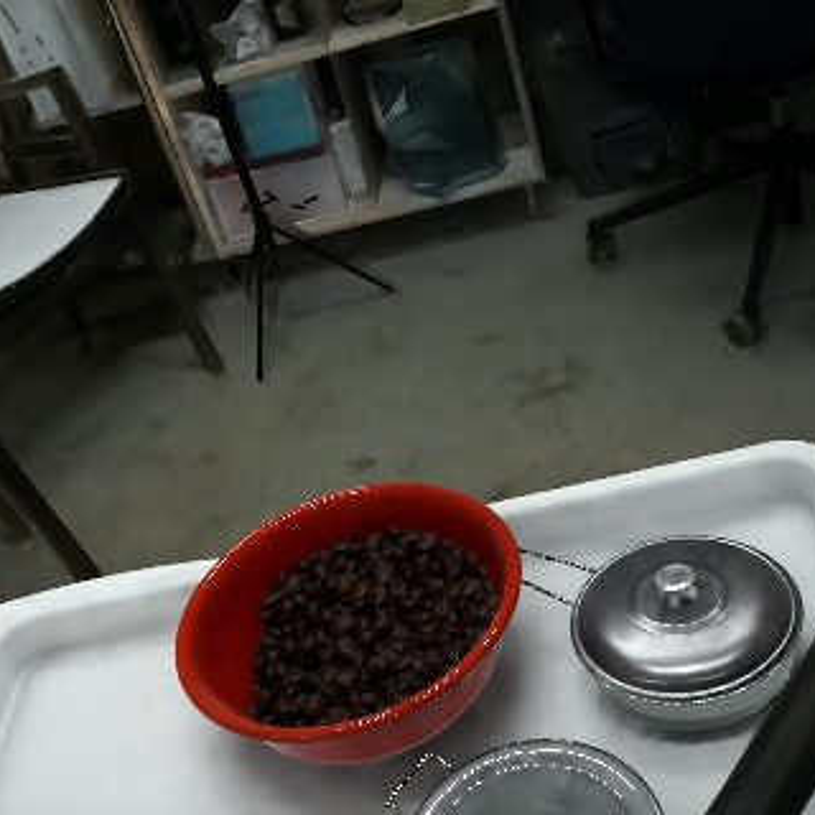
> Would you mind estimating how wide the round lidded container @ x=719, y=599 is?
The width of the round lidded container @ x=719, y=599 is 9.6 cm.
> Which sits closer to the camera, the office chair @ x=683, y=31 or the black frying pan @ x=767, y=765, in this frame?
Of the office chair @ x=683, y=31 and the black frying pan @ x=767, y=765, nearest the camera position is the black frying pan.
> What's the spatial distance between the round lidded container @ x=719, y=599 and the round container @ x=752, y=699?
From the round lidded container @ x=719, y=599 to the round container @ x=752, y=699 it is 4.2 cm.
